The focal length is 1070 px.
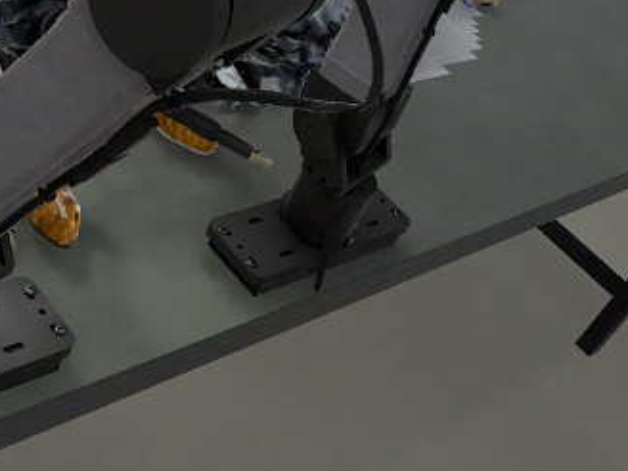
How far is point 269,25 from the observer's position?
440 mm

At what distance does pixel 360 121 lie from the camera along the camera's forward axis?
0.82 metres

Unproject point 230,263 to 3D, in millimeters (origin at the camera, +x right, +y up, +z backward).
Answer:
(-68, -23, -873)

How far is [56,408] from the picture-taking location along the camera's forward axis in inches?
28.47

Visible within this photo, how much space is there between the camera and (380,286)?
98.4 cm

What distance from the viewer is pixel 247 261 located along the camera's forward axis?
0.85 meters

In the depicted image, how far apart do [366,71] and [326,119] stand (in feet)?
0.15

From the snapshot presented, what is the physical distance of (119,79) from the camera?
44.6 cm

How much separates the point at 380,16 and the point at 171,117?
0.796 ft

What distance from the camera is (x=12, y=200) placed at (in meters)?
0.54

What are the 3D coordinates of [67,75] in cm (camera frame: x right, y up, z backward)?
(-10.9, 7.1, -46.9)

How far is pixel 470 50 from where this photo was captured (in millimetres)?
1351

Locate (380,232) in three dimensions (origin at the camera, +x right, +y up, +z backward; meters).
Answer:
(0.057, 0.003, -0.949)

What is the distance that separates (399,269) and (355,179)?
151 mm

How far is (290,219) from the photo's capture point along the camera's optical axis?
35.39 inches
